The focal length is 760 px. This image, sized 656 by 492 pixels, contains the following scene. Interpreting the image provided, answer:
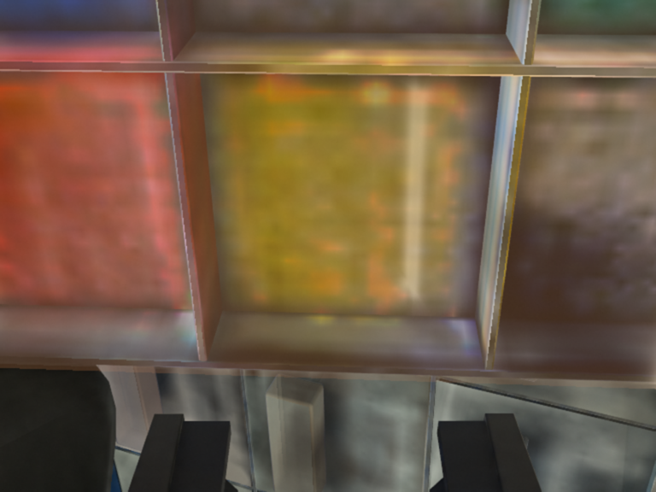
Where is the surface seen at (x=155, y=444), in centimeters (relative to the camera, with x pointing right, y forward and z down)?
(-2.6, 11.7, 3.0)

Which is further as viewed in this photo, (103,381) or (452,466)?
(103,381)

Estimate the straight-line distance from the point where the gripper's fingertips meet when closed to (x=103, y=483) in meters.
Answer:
0.054

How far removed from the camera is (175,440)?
0.386 feet

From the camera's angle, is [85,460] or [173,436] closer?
[173,436]

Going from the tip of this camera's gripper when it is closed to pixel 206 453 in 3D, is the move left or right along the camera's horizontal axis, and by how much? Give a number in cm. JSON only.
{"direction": "left", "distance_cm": 2.0}

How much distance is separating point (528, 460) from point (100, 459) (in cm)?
8.4

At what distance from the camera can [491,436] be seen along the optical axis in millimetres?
118

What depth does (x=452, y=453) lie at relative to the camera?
0.117 meters

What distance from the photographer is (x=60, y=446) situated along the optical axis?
0.449ft

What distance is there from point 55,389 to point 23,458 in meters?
0.013

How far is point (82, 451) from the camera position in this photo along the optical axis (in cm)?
14.4

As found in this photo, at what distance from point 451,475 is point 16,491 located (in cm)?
7.2

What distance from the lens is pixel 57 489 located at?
0.454 feet

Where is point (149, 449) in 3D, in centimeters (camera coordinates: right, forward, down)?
(-2.7, 11.6, 3.1)

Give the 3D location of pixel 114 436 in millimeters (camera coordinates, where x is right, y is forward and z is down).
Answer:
(-45, 160, 40)

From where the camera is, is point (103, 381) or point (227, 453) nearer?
point (227, 453)

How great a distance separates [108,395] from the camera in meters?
0.155

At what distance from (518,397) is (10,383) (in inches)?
4.37

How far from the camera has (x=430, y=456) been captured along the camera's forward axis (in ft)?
0.655

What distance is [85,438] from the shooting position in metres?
0.144

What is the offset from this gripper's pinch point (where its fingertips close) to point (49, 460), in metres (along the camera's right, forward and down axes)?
(-0.050, 0.007, 0.001)
